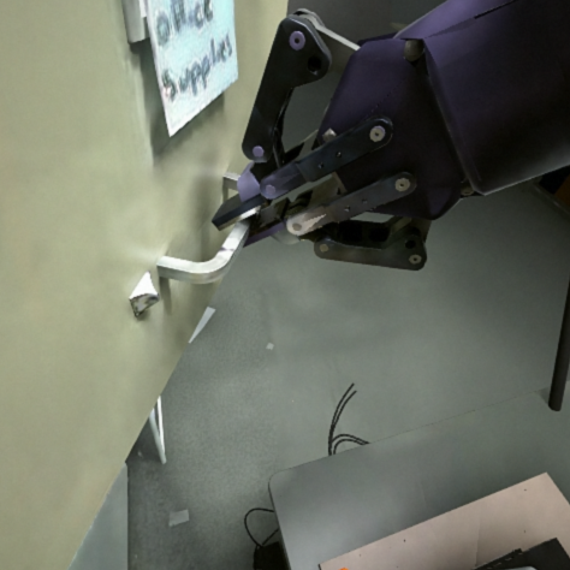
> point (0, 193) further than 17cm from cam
No.
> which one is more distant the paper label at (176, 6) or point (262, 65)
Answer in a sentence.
Point (262, 65), it's more distant.
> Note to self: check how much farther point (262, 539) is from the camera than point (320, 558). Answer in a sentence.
Depth difference is 74.4cm.
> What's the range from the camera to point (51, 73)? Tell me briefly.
Approximately 8.8cm.
